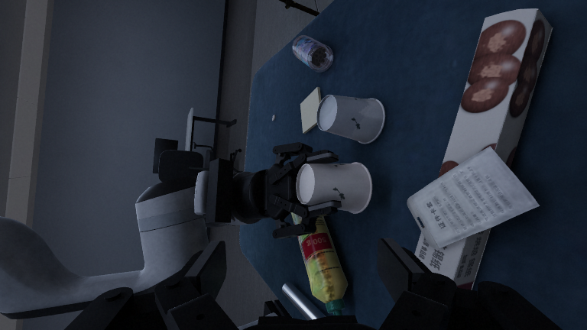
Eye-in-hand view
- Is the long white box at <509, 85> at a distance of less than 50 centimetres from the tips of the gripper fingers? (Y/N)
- Y
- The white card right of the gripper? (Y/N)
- Y
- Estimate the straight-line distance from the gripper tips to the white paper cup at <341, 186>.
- 17.9 centimetres
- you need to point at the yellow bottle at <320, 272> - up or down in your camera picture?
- down
